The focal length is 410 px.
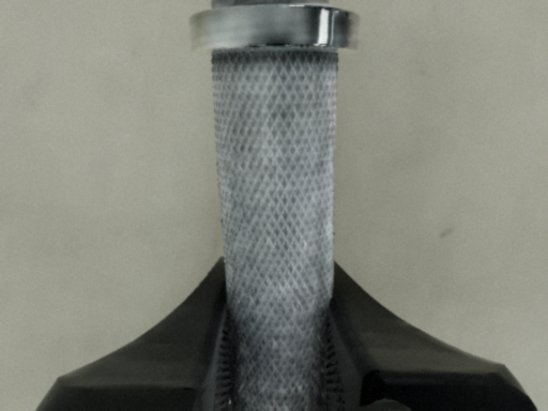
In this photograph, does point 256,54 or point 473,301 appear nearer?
point 256,54

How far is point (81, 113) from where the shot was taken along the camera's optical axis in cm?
15.9

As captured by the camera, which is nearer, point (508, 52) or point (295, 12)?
point (295, 12)

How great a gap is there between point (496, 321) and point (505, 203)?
0.055 metres

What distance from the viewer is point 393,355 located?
0.063 meters

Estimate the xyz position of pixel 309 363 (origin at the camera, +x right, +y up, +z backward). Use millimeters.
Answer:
(8, -35, -90)

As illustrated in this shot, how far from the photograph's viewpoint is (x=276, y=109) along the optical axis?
7.3 cm

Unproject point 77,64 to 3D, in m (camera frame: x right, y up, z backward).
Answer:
(-0.075, 0.054, -0.156)

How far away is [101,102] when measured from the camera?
159 millimetres

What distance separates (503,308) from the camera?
185mm

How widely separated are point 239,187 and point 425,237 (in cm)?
12.3

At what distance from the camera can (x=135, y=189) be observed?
0.166 metres

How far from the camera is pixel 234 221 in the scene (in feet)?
0.272

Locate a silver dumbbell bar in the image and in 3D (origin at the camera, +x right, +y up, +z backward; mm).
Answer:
[278, 107], at (1, 18, -73)

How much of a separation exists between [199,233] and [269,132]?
0.342ft

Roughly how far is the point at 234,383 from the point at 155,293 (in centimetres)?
8.7

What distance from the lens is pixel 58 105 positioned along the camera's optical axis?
158 millimetres

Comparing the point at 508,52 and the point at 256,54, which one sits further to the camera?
the point at 508,52
